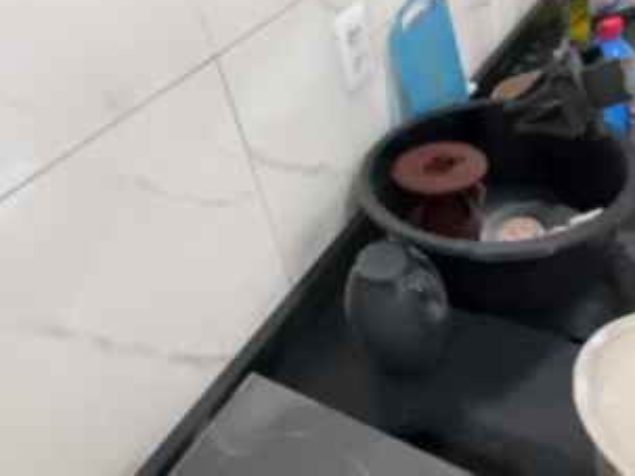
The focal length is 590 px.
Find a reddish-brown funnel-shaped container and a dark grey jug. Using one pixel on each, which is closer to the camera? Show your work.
Reddish-brown funnel-shaped container: pixel (449, 202), depth ≈ 84.5 cm
Dark grey jug: pixel (397, 315), depth ≈ 66.6 cm
Depths: 66.6 < 84.5
Closer to the camera: dark grey jug
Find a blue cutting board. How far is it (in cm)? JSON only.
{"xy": [430, 42], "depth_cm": 102.5}
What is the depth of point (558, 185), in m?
0.972
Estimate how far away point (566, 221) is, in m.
0.875
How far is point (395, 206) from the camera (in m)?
0.967
